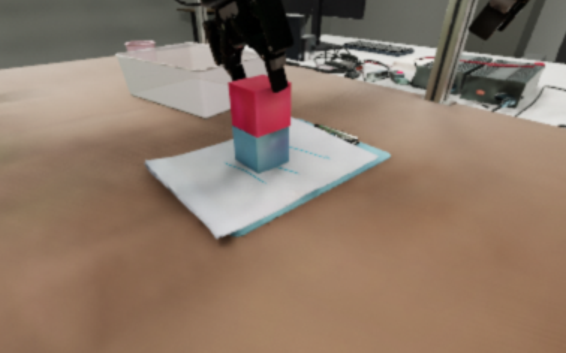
The red block seen at 270,111: less than 0.8 meters from camera?
yes
how far away is the grey power supply seen at 514,86 from the camera in this shot
Answer in metres. Leave out the unit.
0.717
How far into the scene is point 6,111, counting from the camera? Answer in metres. Leave out the unit.
0.690
Depth estimate for the blue block seen at 277,150, please. Answer in metres. Leave out the unit.
0.450
distance the red block seen at 270,111 and the blue block seen at 277,150
Answer in metres. Leave out the unit.
0.065
